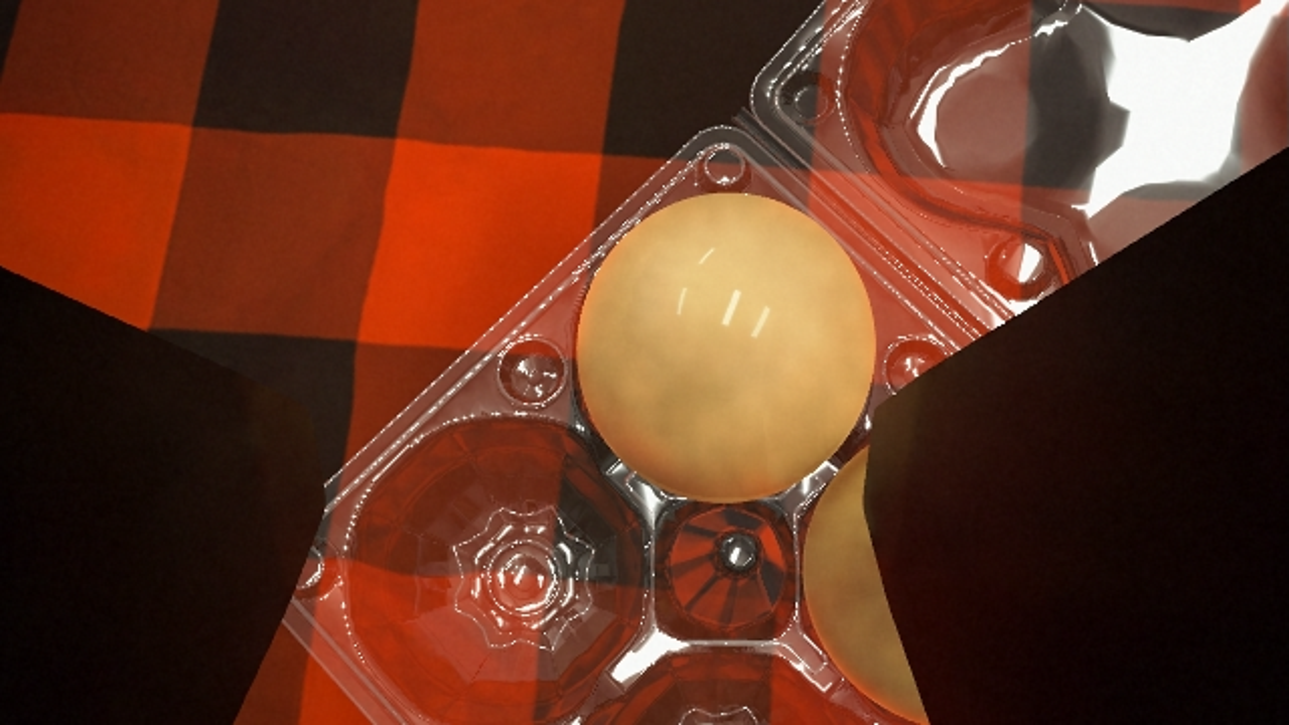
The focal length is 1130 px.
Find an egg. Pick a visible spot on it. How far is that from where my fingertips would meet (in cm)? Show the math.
Where the fingertips would meet: at (593, 452), depth ≈ 10.8 cm
Egg: at (744, 284), depth ≈ 14.1 cm
Ahead = object depth - fingertip depth = 14.1 - 10.8 = 3.3 cm
Right of the fingertips ≈ 1.7 cm
Down from the fingertips ≈ -1.8 cm
Straight-line distance = sqrt(ahead^2 + right^2 + down^2) = sqrt(3.3^2 + 1.7^2 + (-1.8)^2) = 4.1 cm
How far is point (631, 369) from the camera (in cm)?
14.9
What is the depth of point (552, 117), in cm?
22.1
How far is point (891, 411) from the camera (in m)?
0.098
